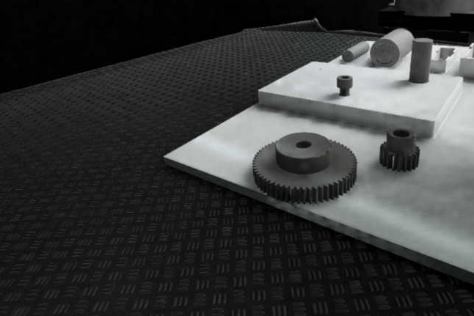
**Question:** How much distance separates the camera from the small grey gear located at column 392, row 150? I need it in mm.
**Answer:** About 220 mm.

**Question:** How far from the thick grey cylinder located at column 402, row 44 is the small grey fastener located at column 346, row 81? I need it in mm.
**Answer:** Roughly 150 mm in a straight line.

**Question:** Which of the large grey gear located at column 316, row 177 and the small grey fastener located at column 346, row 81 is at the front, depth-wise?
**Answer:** The large grey gear is closer to the camera.

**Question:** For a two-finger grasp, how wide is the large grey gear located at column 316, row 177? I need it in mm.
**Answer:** Maybe 60 mm.

